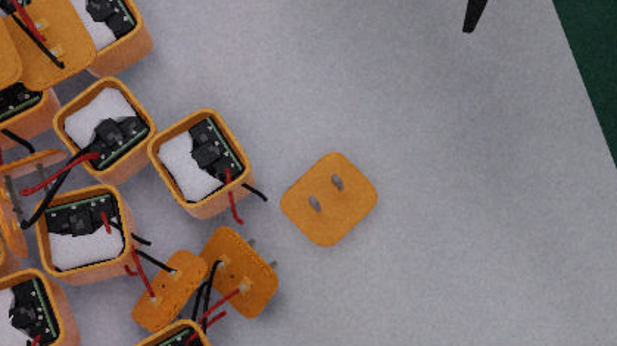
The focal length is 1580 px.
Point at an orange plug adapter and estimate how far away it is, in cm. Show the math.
Pixel: (223, 164)
Endpoints: (175, 123), (242, 224)
Span in pixels = sqrt((242 - 175)**2 + (224 - 123)**2) = 121 px
Actual span ~ 4.8 cm
Depth = focal length * actual span / span in pixels = 1580 * 4.8 / 121 = 62.7 cm
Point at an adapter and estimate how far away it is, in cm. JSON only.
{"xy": [109, 3], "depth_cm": 62.6}
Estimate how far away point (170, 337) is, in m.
0.596
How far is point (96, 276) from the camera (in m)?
0.614
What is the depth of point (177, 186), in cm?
61.8
